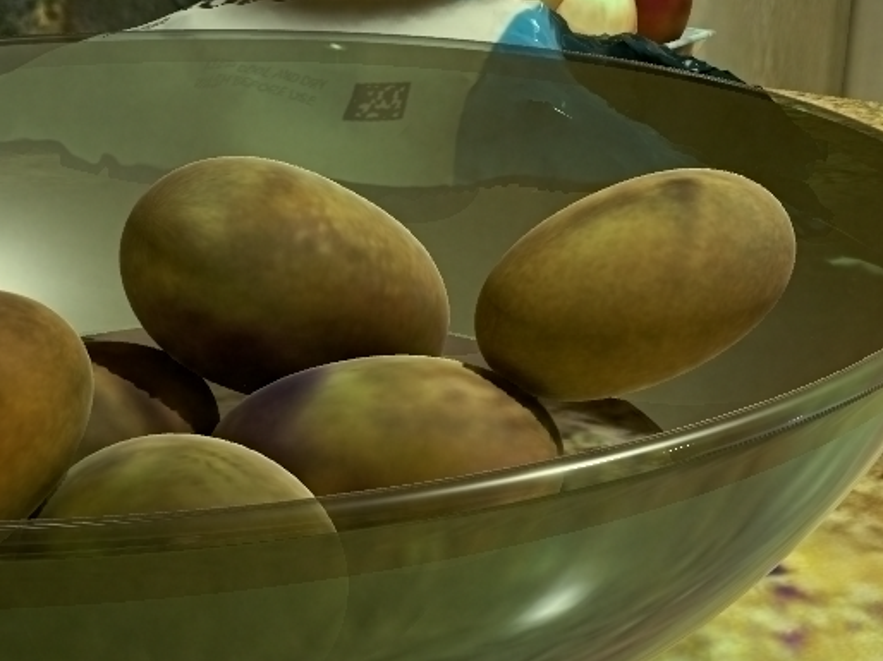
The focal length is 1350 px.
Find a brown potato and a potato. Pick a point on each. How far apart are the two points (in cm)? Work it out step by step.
Brown potato: pixel (626, 325), depth ≈ 28.0 cm
Potato: pixel (253, 260), depth ≈ 28.1 cm
Gap in the image plane ≈ 7.9 cm
Depth gap = 28.1 - 28.0 = 0.1 cm
Straight-line distance = sqrt(gap in the image plane^2 + depth gap^2) = sqrt(7.9^2 + 0.1^2) = 7.9 cm
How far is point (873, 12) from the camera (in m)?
2.138
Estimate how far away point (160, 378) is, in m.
0.291
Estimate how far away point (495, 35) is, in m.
0.468
